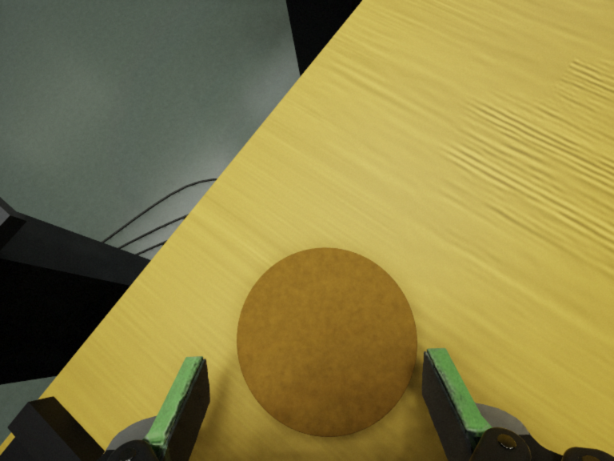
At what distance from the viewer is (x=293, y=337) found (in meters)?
0.172

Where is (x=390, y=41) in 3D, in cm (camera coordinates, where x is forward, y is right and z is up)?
(21.9, 5.3, 11.9)

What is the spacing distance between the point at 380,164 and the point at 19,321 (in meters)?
0.367

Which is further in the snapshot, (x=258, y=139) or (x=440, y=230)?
(x=258, y=139)

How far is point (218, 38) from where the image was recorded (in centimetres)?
121.0

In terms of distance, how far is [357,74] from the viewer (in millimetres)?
215

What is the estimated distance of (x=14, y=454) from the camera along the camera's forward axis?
0.172 m

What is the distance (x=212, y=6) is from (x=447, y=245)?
1.414 meters

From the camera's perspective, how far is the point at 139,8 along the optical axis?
4.244ft

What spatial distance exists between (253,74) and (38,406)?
1.155m

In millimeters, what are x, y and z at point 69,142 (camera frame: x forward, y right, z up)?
(1160, -794, 292)

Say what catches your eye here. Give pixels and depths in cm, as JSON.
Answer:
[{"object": "brown round coaster", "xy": [322, 381], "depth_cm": 16.5}]

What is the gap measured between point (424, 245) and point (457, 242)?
1.7 centimetres

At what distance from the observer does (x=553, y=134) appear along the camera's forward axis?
19.0cm

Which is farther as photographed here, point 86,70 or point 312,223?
point 86,70

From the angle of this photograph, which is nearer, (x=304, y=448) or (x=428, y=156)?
(x=304, y=448)

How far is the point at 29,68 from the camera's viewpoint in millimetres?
1273

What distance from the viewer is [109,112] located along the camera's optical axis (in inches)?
46.30
